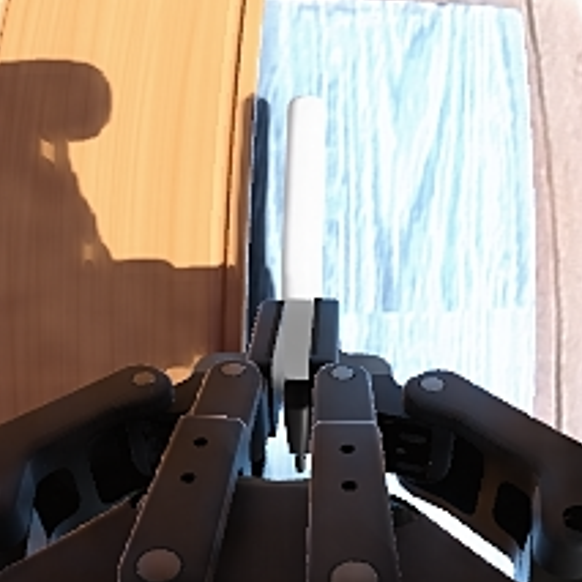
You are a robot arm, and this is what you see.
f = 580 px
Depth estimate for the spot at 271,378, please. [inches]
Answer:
5.2 inches.
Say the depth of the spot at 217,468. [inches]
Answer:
3.5 inches.
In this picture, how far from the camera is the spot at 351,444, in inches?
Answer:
3.7 inches.
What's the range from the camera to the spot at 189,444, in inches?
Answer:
3.7 inches.
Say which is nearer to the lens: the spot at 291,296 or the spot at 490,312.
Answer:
The spot at 291,296.
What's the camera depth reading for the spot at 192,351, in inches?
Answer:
7.6 inches.
